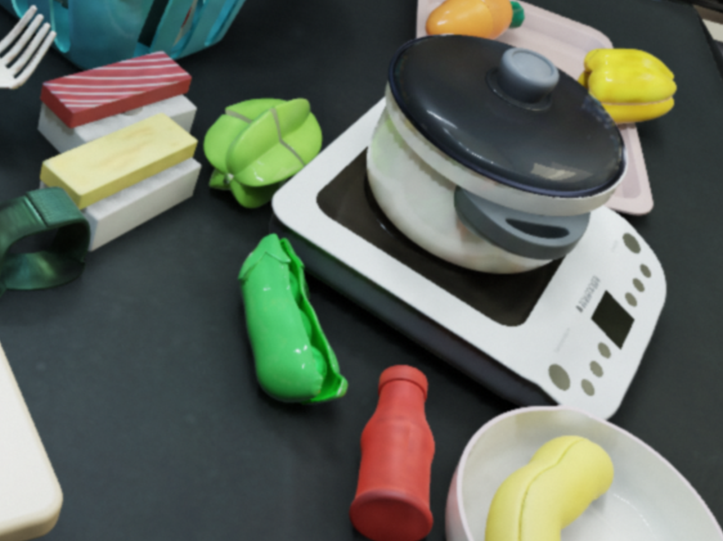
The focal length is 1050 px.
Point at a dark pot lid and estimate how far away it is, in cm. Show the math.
Pixel: (495, 106)
Endpoints: (393, 56), (623, 171)
Size in the image = sqrt((623 - 393)^2 + (171 - 56)^2) = 257 px
Physical size: about 11.5 cm
Depth = focal length * physical size / size in the image = 1050 * 11.5 / 257 = 47.0 cm
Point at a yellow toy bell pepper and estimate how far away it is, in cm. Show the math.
Pixel: (616, 72)
Endpoints: (629, 48), (629, 102)
Size in the image = 102 - 48 = 54 px
Physical size: about 3.5 cm
Depth = focal length * physical size / size in the image = 1050 * 3.5 / 54 = 68.1 cm
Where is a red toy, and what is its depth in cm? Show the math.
Pixel: (396, 440)
Endpoints: (361, 454), (433, 455)
Size in the image = sqrt((433 - 361)^2 + (455 - 454)^2) = 72 px
Physical size: about 2.9 cm
Depth = focal length * physical size / size in the image = 1050 * 2.9 / 72 = 42.3 cm
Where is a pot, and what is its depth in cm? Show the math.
Pixel: (443, 211)
Endpoints: (366, 157), (589, 221)
Size in the image = sqrt((589 - 366)^2 + (221 - 157)^2) = 232 px
Physical size: about 10.5 cm
Depth = focal length * physical size / size in the image = 1050 * 10.5 / 232 = 47.5 cm
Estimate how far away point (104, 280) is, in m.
0.465
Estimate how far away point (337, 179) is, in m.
0.510
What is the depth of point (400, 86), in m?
0.463
